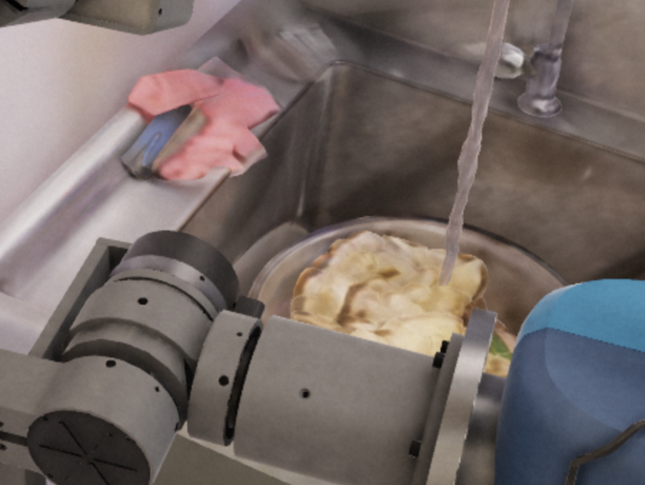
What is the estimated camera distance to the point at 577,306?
87.1 centimetres

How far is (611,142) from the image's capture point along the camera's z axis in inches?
64.42

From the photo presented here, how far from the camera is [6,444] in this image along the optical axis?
88.7cm

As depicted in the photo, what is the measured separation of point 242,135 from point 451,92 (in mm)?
272

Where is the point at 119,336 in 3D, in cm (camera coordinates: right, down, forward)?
(-12.5, 5.8, 89.2)

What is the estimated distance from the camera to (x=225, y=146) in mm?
1539

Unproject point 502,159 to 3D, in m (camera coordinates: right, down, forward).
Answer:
(0.210, -0.097, 1.694)

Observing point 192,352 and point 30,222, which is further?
point 30,222

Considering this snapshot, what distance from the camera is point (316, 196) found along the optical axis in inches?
72.31

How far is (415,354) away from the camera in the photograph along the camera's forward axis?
2.984 ft

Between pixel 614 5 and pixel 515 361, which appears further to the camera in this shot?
pixel 614 5

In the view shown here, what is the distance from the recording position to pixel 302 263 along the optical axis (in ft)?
5.397

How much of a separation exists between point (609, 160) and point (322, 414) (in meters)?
0.844

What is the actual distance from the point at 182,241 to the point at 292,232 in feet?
2.750

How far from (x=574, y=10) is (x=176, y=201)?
50.8 cm

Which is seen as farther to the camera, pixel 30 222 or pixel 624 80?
pixel 624 80

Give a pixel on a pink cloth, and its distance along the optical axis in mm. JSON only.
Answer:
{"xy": [249, 105], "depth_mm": 1606}

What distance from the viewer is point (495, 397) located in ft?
2.892
